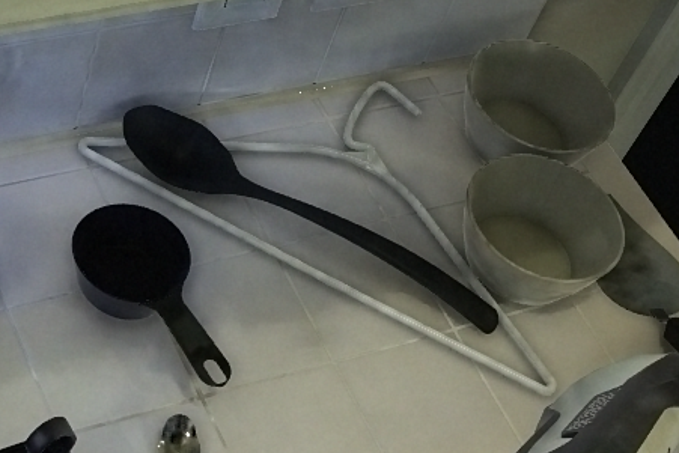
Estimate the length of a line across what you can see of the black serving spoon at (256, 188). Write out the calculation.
Real size: about 32.9 cm
Edges: (122, 122), (495, 308)
Apparent size = sqrt((495 - 122)^2 + (308 - 122)^2) = 417 px
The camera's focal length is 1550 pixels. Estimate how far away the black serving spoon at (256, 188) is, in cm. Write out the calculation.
Distance from the camera = focal length * real size / apparent size = 1550 * 32.9 / 417 = 122.3 cm
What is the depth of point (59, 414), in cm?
110.0
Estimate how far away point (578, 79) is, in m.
1.344
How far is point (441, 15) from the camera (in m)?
1.331
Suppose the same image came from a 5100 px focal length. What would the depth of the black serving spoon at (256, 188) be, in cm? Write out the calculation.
Distance from the camera = focal length * real size / apparent size = 5100 * 32.9 / 417 = 402.4 cm
